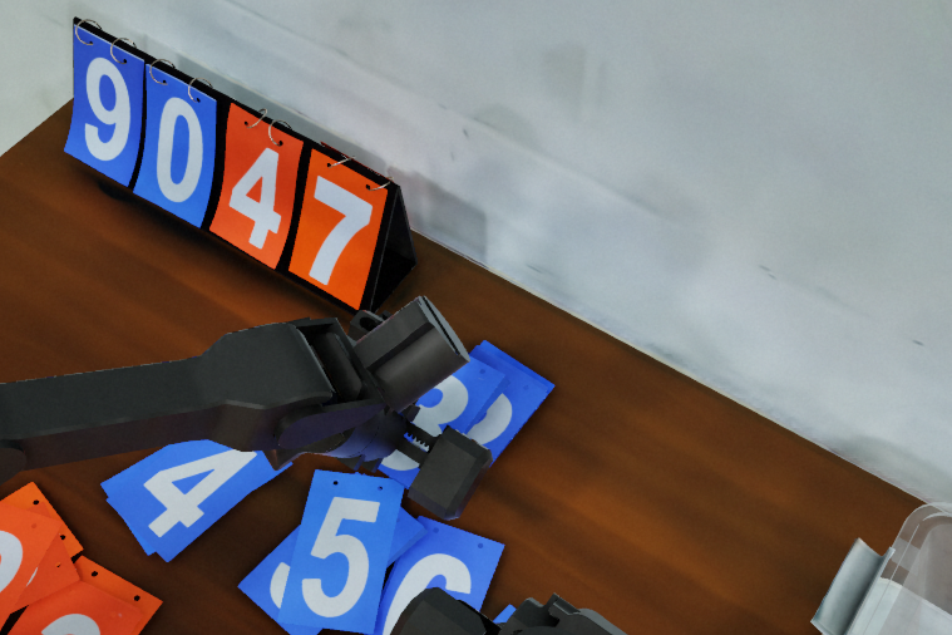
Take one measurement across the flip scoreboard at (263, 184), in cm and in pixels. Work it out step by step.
Real span ≈ 37.1 cm
Opposite edges: (72, 78), (412, 268)
Apparent span = √((412 − 72)² + (268 − 78)²) = 389 px
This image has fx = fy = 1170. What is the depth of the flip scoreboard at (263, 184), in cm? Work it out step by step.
Distance from the camera = focal length × real span ÷ apparent span = 1170 × 37.1 ÷ 389 = 111.6 cm
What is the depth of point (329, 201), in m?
1.040
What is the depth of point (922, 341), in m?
0.946
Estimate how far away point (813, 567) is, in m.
0.999
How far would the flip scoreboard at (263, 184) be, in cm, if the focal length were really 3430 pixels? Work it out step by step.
Distance from the camera = focal length × real span ÷ apparent span = 3430 × 37.1 ÷ 389 = 327.1 cm
